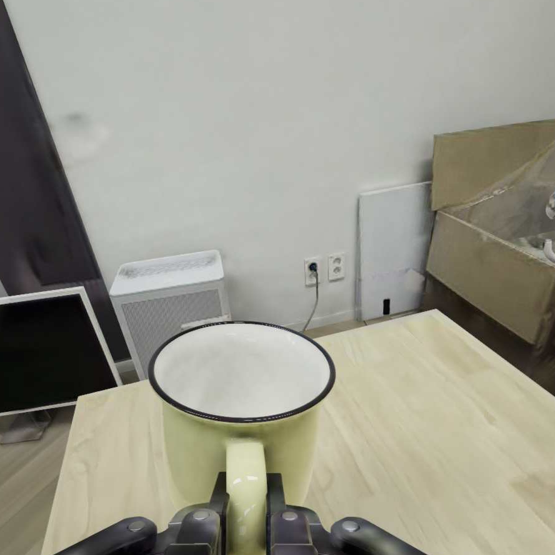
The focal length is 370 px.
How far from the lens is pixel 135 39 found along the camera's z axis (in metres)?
1.131

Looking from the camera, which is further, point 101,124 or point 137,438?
point 101,124

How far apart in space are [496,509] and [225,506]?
0.921 feet

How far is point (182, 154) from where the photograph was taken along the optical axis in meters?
1.287

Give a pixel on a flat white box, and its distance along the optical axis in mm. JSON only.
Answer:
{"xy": [396, 264], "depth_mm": 1671}

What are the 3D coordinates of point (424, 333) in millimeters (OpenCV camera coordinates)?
(199, 79, 509)

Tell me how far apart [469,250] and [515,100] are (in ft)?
2.204

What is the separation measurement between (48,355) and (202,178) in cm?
77.2

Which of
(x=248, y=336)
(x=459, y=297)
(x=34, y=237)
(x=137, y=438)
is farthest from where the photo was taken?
(x=459, y=297)

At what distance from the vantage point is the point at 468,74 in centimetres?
145.9

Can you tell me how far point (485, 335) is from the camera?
4.392 ft

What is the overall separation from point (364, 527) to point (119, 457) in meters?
0.334

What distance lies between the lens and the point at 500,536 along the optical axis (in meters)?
0.272

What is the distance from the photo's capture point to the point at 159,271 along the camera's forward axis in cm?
126.5

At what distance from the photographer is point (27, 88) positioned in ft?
3.569

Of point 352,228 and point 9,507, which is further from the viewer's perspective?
point 352,228

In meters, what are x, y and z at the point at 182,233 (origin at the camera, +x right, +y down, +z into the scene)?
(-0.356, -0.155, 1.393)

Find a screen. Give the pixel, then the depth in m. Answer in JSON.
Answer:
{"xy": [21, 350], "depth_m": 1.084}

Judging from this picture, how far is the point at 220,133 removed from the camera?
129.6cm
